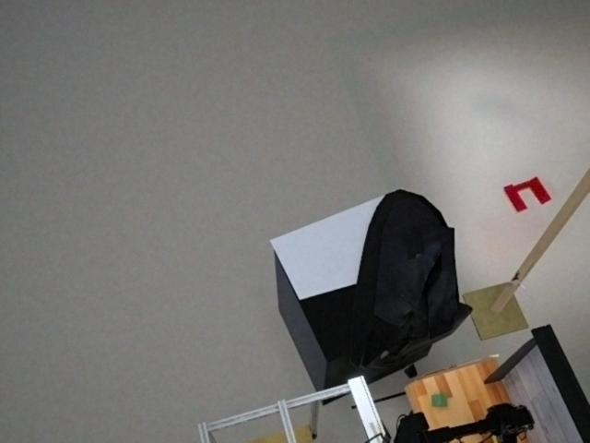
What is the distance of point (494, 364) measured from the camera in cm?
181.8

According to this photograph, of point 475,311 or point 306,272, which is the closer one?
point 306,272

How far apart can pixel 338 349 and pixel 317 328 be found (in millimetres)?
85

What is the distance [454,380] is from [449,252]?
1.241ft

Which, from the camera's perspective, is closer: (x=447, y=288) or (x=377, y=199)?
(x=447, y=288)

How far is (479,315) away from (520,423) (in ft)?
3.391

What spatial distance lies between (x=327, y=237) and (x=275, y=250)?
0.164 m

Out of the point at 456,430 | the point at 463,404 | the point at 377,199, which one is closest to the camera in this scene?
the point at 456,430

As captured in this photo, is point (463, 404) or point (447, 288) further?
point (447, 288)

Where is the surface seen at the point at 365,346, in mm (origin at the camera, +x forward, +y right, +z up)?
(1861, 193, -342)

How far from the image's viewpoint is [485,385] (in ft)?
5.877

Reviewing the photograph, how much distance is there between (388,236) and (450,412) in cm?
52.7

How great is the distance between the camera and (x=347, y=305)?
6.416 ft

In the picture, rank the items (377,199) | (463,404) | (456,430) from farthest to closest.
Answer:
(377,199)
(463,404)
(456,430)

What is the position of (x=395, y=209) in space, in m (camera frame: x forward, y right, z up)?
(2.070, 0.307, 0.038)

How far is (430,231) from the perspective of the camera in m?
2.029

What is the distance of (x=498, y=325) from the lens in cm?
241.7

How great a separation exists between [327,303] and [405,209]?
38.1 cm

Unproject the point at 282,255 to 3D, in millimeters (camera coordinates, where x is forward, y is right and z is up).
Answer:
(2030, -37, -100)

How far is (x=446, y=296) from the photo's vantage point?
74.57 inches

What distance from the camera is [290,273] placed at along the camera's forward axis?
6.565 feet

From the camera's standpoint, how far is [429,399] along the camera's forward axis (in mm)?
1775

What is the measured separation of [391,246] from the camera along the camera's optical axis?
6.526ft
